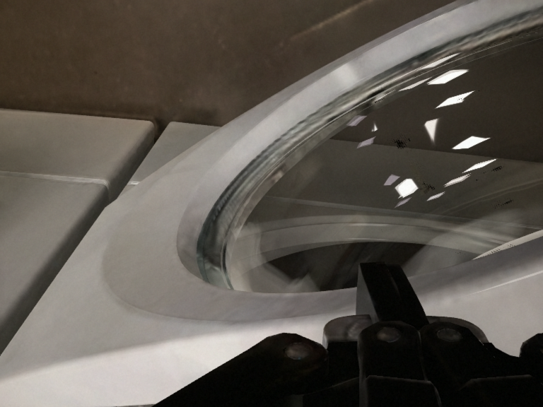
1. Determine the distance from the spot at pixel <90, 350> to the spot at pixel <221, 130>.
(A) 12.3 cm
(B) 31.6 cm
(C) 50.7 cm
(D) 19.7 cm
B
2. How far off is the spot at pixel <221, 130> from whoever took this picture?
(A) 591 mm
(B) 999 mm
A
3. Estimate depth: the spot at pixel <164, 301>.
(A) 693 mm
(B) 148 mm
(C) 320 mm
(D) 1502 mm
C
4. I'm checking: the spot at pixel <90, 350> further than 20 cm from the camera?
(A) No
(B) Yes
B
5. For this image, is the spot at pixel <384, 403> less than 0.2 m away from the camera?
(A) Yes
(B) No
A
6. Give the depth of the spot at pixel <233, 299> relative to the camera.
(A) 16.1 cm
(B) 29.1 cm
B
